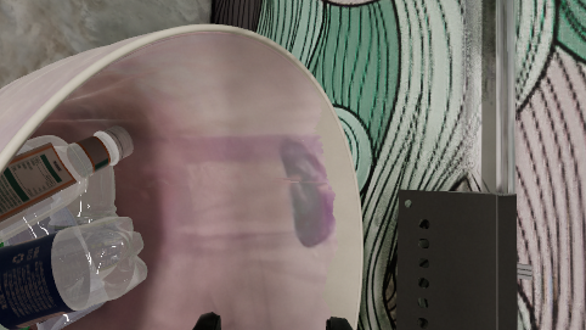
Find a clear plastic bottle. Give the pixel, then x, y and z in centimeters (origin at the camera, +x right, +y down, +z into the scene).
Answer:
(43, 287), at (-15.7, 7.7, 23.4)

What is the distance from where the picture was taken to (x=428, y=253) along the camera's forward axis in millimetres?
270

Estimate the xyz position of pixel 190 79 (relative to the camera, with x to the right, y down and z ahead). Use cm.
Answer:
(-6.7, -5.6, 24.3)

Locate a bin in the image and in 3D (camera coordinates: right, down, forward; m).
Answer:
(351, 267), at (0.044, 0.076, 0.297)

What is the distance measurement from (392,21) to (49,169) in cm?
38.7

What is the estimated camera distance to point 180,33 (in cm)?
14.4

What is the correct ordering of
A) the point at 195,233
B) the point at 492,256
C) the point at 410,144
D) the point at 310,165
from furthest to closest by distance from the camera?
the point at 410,144, the point at 195,233, the point at 310,165, the point at 492,256

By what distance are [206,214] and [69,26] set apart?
0.252 meters

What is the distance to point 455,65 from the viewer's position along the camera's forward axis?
16.22 inches

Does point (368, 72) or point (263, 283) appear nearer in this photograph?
point (263, 283)

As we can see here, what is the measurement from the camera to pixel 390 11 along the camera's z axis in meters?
0.452

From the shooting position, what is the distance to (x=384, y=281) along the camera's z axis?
0.445m

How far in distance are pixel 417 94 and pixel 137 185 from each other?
32.2 cm

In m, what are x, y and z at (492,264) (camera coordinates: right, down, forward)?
(0.122, 0.061, 0.249)

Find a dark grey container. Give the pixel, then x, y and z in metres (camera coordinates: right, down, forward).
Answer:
[475,262], at (0.114, 0.061, 0.254)

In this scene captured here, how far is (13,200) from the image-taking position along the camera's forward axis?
0.240m

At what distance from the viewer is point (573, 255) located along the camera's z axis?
355 millimetres

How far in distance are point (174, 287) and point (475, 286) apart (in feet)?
0.838

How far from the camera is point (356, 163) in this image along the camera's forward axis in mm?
469

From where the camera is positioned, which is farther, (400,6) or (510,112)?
(400,6)
